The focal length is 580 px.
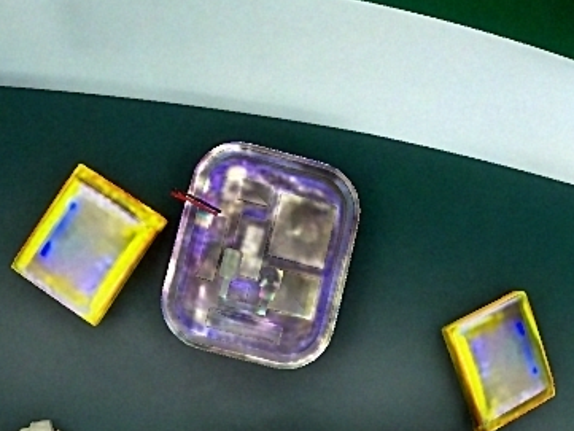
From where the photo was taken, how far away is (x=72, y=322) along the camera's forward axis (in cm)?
13.5

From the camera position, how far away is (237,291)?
0.444 feet

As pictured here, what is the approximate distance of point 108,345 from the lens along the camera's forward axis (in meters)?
0.14

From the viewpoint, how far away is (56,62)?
0.472ft

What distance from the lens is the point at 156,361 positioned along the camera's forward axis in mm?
136

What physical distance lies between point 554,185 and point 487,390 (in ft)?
0.20

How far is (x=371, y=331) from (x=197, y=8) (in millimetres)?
97

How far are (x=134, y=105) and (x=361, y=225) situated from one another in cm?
6.6

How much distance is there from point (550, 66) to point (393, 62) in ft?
0.18

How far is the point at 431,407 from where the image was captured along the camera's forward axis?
145mm

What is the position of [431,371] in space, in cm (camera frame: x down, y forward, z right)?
(4.0, 14.7, 3.9)

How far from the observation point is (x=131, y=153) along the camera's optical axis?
14.3 centimetres

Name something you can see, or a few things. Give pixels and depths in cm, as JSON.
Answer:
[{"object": "white rail", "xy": [480, 93], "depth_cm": 16.1}, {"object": "clear rounded rectangular module", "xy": [285, 210], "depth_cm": 13.9}]

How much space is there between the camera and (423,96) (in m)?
0.16

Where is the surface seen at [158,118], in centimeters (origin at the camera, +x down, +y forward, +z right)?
(-2.5, 14.6, -3.3)
